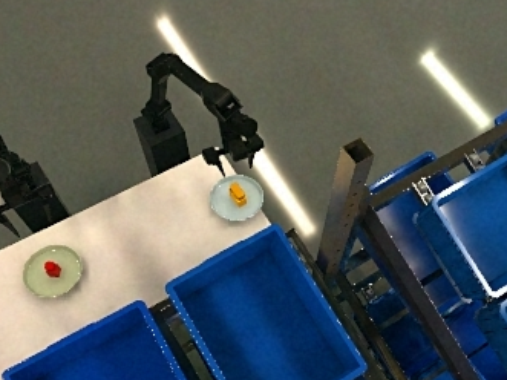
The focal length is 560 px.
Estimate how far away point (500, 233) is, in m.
1.598
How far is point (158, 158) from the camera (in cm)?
210.9
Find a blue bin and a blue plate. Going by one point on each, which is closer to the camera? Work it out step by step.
Blue bin: at (279, 302), depth ≈ 168.0 cm
Blue plate: at (219, 193), depth ≈ 194.0 cm
Comparison: 168.0 < 194.0
Closer to the camera: blue bin
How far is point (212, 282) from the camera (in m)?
1.667
